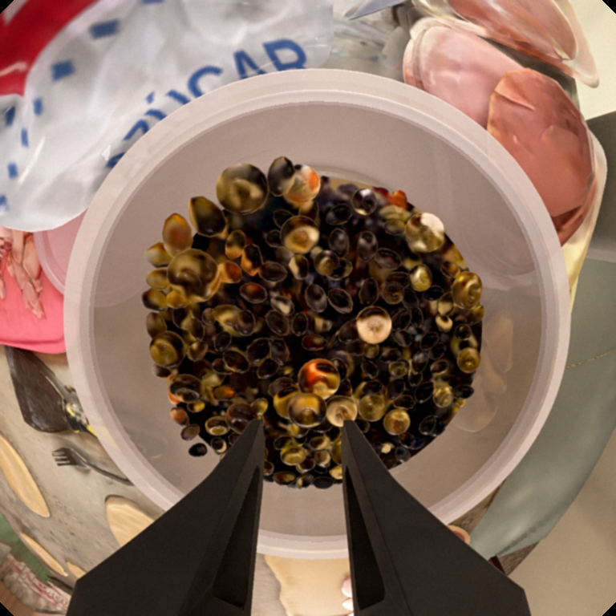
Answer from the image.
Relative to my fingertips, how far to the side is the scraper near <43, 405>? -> Left by 0.27 m.
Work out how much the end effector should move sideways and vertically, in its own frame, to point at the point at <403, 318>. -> Right by 0.04 m and up by 0.02 m.
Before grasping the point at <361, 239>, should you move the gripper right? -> Yep.
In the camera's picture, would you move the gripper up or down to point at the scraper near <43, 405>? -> Down.
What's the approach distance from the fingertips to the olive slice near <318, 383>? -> Approximately 0.03 m.
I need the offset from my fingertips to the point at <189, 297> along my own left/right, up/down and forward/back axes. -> Left by 0.05 m, up by 0.03 m and forward by 0.04 m.
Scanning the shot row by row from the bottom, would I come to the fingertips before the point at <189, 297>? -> Yep.
